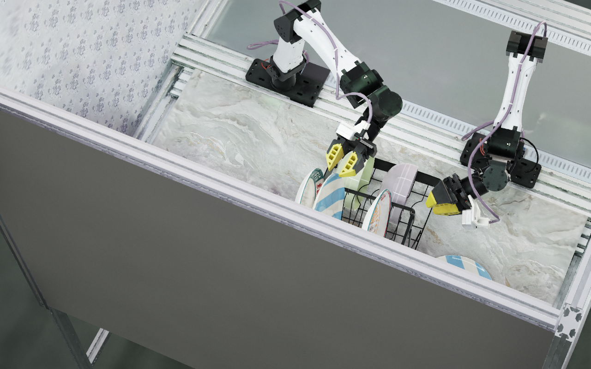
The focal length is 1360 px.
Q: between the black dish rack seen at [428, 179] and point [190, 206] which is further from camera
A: the black dish rack seen at [428, 179]
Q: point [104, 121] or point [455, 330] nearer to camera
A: point [455, 330]
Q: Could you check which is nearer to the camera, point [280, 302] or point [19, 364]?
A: point [280, 302]
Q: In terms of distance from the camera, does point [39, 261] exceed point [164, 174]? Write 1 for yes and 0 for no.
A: 1
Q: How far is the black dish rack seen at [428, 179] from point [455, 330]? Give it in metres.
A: ~1.06 metres
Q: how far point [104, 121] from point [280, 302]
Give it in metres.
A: ~0.96 metres
